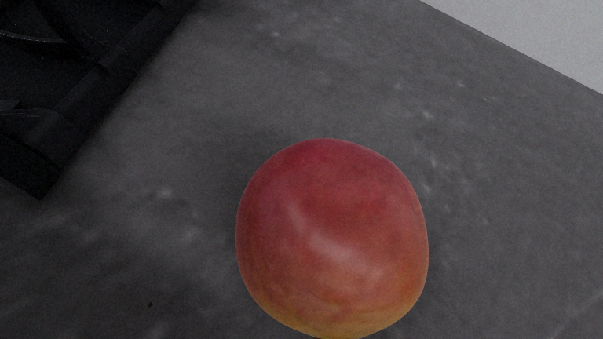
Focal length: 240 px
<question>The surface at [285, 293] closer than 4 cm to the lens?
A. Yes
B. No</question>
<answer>B. No</answer>
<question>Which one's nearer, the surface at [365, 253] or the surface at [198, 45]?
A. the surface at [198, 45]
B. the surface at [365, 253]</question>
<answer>B. the surface at [365, 253]</answer>
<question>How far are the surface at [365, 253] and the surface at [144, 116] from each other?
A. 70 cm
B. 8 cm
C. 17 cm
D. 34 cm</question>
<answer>C. 17 cm</answer>
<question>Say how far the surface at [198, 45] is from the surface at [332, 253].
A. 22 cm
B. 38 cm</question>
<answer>A. 22 cm</answer>
